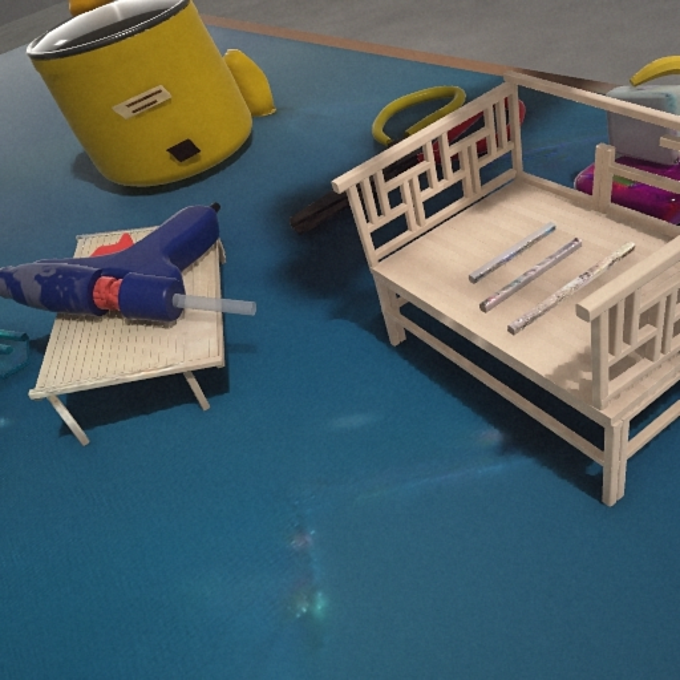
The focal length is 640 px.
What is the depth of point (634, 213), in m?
0.279
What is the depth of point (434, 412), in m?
0.296
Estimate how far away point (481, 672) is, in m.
0.209
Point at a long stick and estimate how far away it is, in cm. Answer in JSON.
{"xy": [485, 308], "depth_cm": 25.8}
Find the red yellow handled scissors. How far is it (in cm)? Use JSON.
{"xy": [380, 124], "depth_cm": 52.0}
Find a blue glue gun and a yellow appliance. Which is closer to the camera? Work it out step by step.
Blue glue gun: at (146, 276), depth ≈ 33.5 cm
Yellow appliance: at (125, 125), depth ≈ 50.9 cm
Compare the depths: 33.5 < 50.9
Answer: blue glue gun
